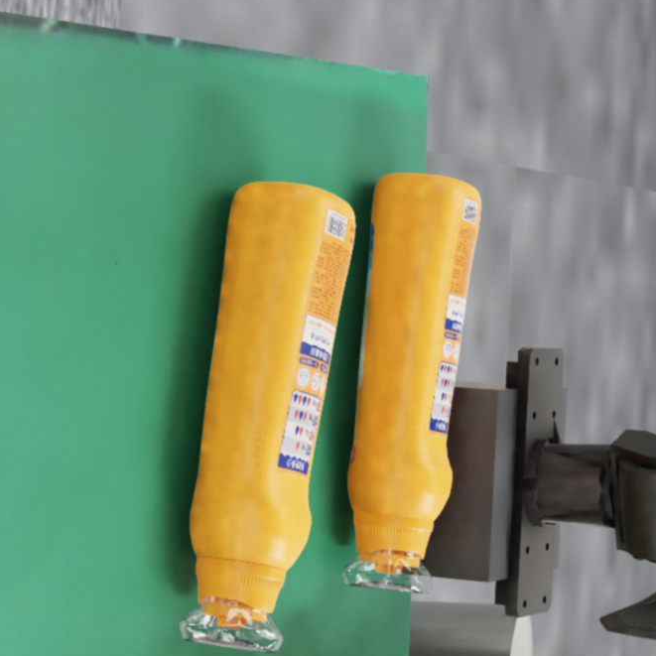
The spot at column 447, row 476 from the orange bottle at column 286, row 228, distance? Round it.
1 ft
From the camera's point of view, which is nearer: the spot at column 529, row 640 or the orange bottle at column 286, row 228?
the orange bottle at column 286, row 228
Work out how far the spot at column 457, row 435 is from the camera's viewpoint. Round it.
6 ft
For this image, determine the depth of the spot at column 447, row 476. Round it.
6 ft
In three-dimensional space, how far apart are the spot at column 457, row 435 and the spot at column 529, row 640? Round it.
1 ft
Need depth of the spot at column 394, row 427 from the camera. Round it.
6 ft
